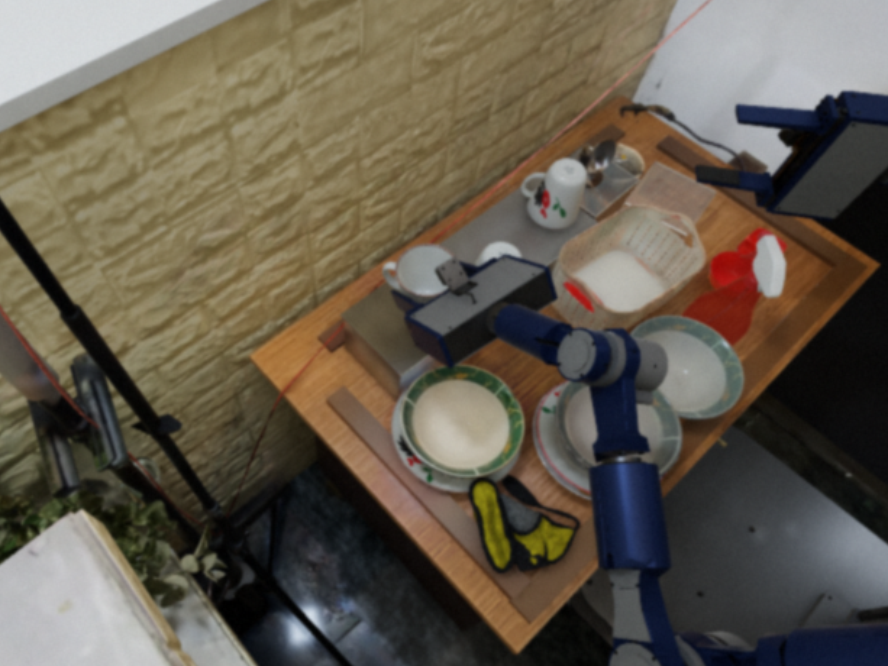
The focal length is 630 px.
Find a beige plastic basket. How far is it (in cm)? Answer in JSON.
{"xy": [603, 254], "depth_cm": 111.7}
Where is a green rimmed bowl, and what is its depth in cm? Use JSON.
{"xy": [442, 427], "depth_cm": 95.0}
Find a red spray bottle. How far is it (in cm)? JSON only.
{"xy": [740, 301], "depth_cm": 91.8}
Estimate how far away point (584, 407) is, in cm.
93.7
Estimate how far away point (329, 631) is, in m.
1.477
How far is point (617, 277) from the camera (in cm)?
109.7
